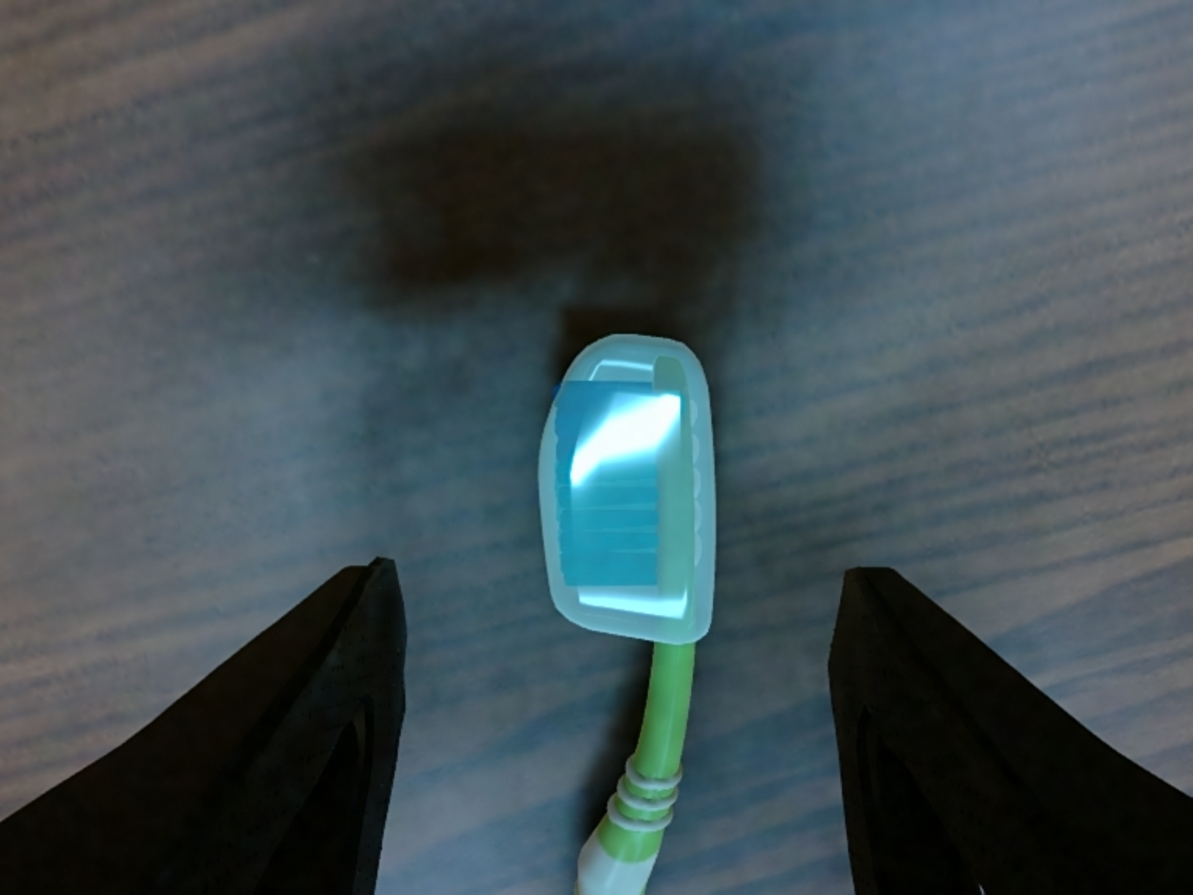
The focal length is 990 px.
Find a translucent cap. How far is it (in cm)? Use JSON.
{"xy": [633, 552], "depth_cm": 12.1}
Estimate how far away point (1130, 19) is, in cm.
12.2
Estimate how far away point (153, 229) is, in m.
0.131
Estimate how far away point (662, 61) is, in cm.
12.5
